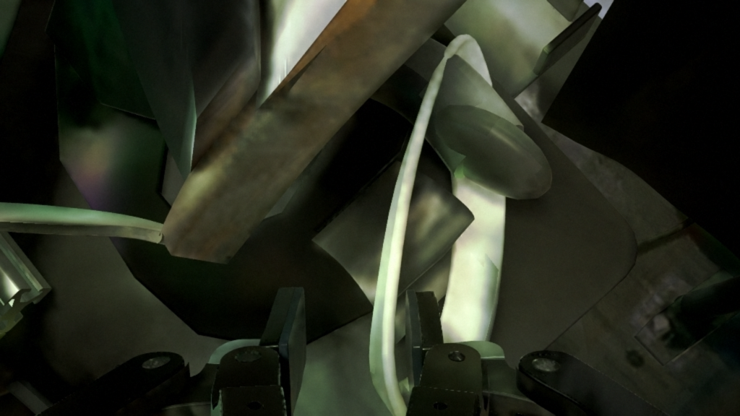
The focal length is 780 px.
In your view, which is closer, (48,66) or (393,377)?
(393,377)

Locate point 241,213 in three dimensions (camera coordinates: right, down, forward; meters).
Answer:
(-0.029, 0.001, 0.179)

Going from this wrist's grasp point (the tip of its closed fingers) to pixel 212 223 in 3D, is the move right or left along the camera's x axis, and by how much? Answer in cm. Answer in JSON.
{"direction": "left", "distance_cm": 3.1}

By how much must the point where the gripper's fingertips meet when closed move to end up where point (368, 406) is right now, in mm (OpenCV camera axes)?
(3, 32, 38)

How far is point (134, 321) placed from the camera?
0.256 meters

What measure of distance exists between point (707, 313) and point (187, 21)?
0.999 m

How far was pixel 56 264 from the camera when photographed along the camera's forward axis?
0.855 feet

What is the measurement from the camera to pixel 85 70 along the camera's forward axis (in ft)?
0.871

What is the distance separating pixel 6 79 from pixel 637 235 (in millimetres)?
990

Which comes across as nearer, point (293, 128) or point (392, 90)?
point (293, 128)

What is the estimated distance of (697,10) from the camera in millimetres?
747

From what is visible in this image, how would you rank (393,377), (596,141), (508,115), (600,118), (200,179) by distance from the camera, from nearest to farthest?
1. (200,179)
2. (393,377)
3. (508,115)
4. (600,118)
5. (596,141)

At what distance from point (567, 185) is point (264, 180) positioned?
12.8cm

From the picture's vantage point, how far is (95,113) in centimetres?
26.8

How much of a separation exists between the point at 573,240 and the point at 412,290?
0.269 feet

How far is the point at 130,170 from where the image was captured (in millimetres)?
263

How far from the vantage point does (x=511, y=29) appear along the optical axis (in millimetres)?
281

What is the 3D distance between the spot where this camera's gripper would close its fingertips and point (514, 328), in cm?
6.7

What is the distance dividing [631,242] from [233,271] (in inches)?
5.21

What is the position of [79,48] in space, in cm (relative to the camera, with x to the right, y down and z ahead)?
(-9.7, -5.3, 26.1)

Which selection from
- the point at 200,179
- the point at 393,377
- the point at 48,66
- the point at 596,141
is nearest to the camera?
the point at 200,179

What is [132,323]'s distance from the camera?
25.6 cm

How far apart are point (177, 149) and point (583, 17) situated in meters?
0.160

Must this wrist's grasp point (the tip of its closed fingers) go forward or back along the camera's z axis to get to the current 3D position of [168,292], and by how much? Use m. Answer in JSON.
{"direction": "forward", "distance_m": 0.041}

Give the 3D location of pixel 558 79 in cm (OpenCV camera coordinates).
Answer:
(28.3, -19.4, 117.8)

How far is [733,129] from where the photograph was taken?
88.3 centimetres
